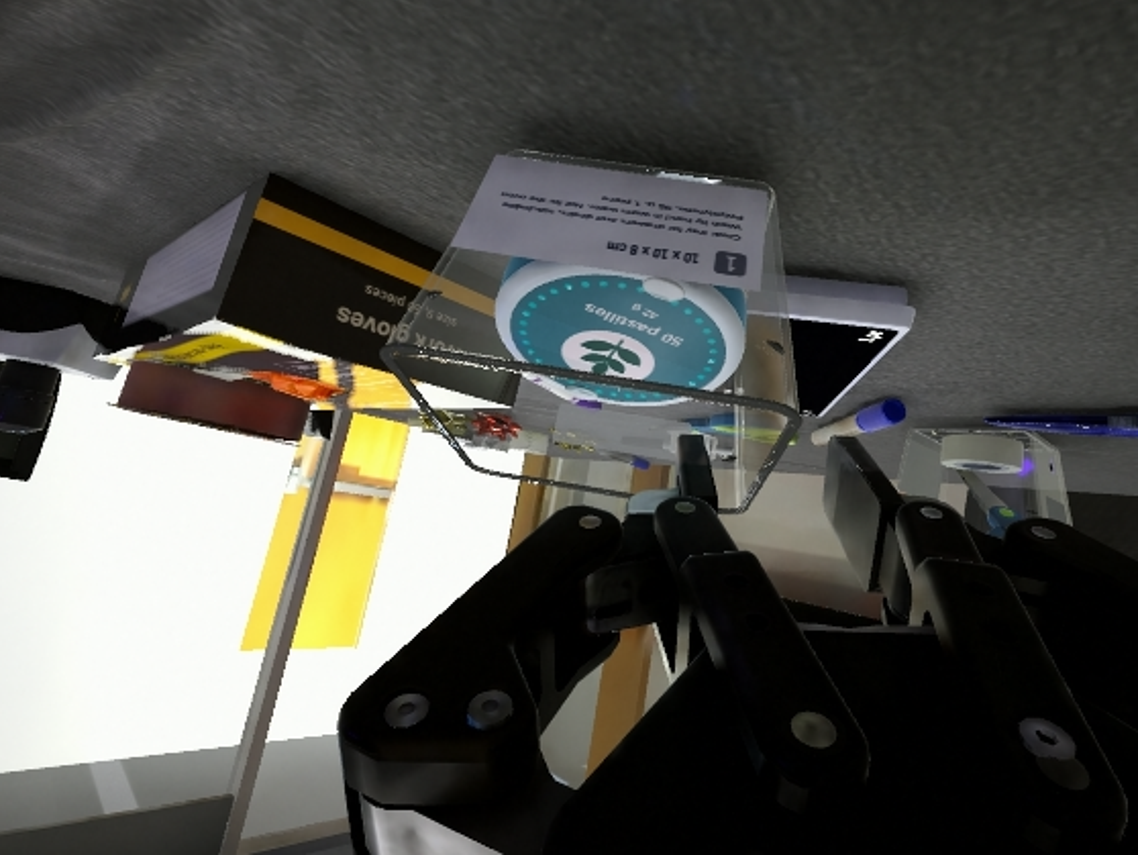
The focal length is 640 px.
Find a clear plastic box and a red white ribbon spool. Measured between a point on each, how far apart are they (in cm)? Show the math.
Clear plastic box: pixel (614, 278), depth ≈ 15.9 cm
Red white ribbon spool: pixel (241, 398), depth ≈ 34.7 cm
Offset in the image plane ≈ 21.6 cm
Depth offset = 34.7 − 15.9 = 18.8 cm
Distance = √(offset in the image plane² + depth offset²) = √(21.6² + 18.8²) = 28.6 cm
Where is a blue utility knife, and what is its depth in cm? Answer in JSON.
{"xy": [1055, 423], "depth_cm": 37.3}
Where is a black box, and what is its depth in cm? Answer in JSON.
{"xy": [241, 298], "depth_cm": 22.5}
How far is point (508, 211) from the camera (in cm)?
17.0
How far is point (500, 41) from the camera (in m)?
0.148
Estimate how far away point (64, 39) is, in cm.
17.2
